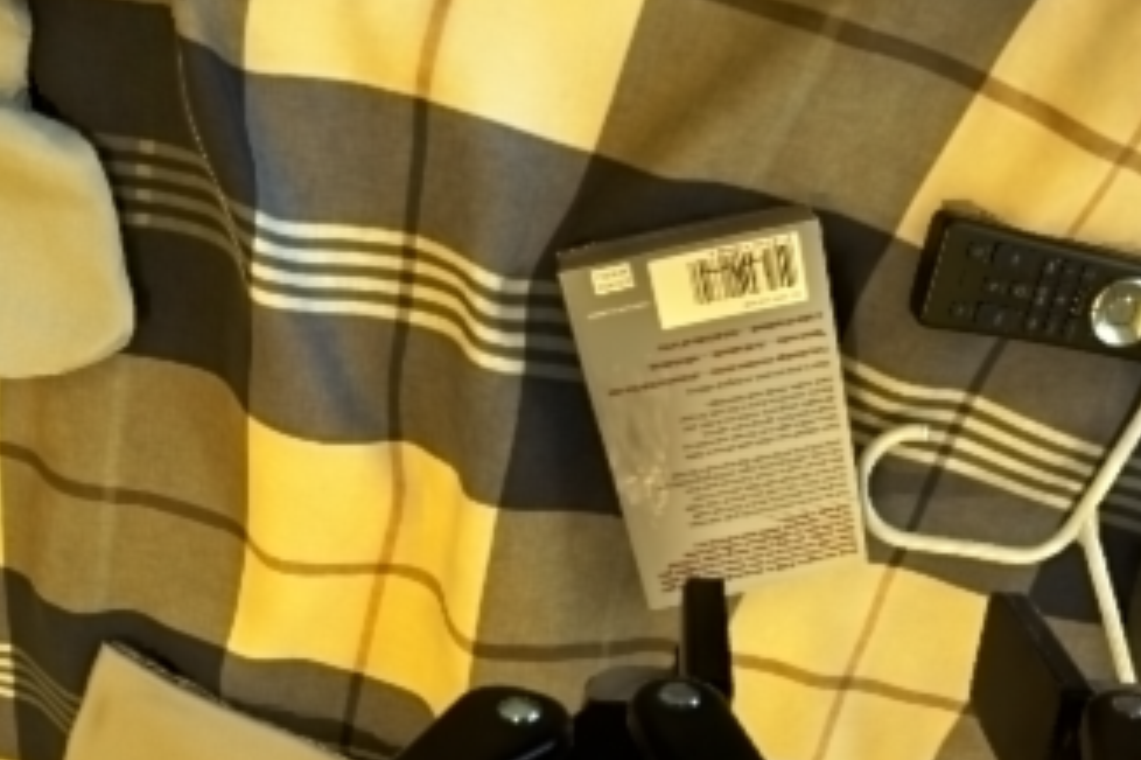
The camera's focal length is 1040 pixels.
Can you estimate how wide the grey paperback book actually is? Use meters. Leave out the unit.
0.103
Say how far the grey paperback book at [726, 394] is from the white clothes hanger at [1086, 520]. Use meters. Leave out the unit.
0.173
